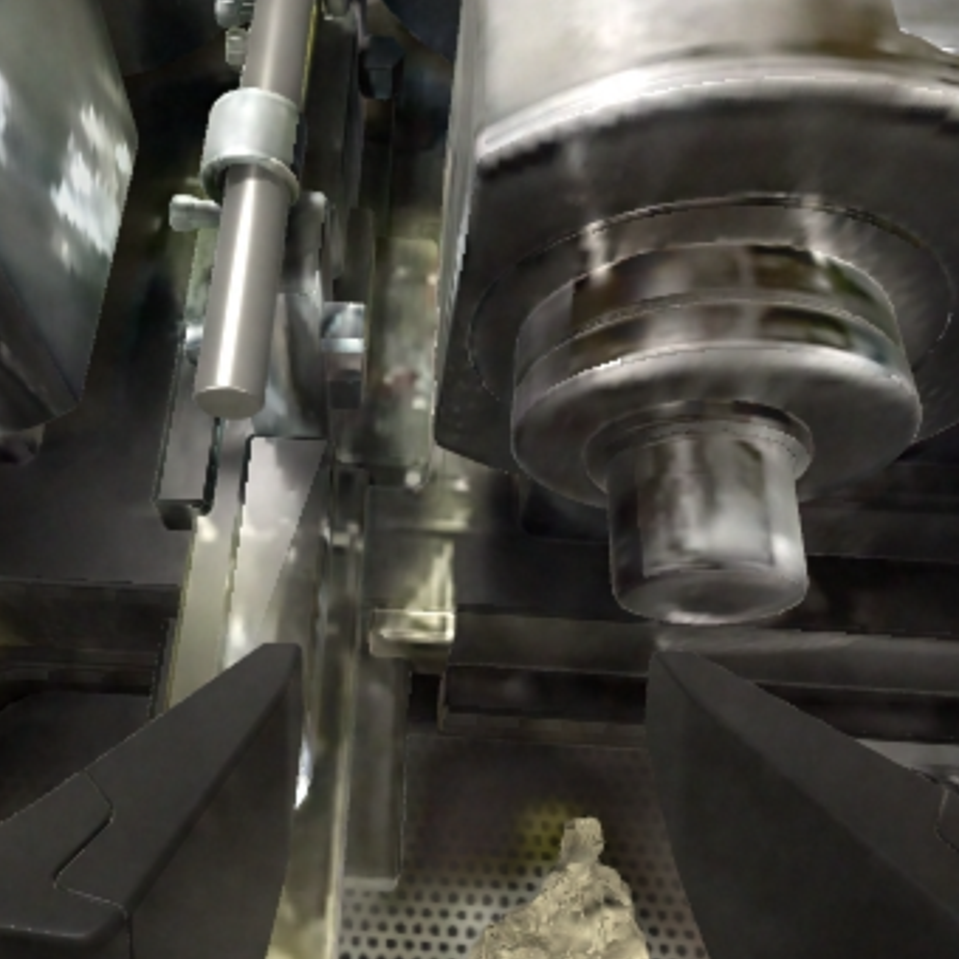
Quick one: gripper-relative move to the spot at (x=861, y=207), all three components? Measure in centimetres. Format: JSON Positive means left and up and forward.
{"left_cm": -5.9, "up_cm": 4.8, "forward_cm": 5.4}

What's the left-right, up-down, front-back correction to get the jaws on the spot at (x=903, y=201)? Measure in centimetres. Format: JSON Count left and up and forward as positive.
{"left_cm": -6.4, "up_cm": 4.9, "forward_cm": 5.3}

